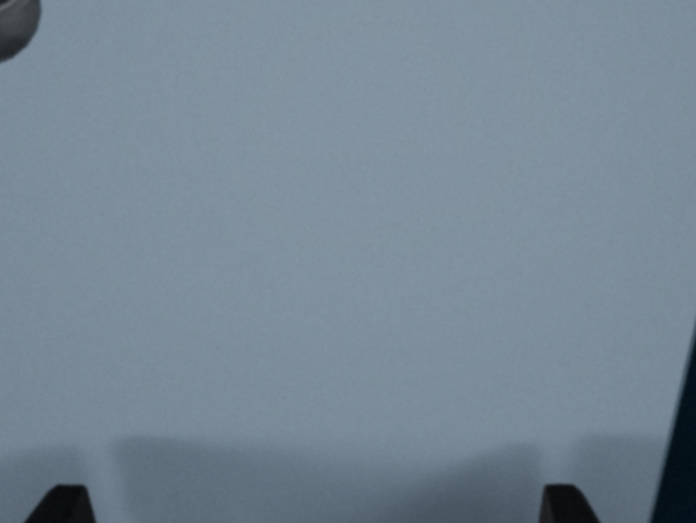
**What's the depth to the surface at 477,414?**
4.7 in

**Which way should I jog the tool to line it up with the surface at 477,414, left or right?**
right

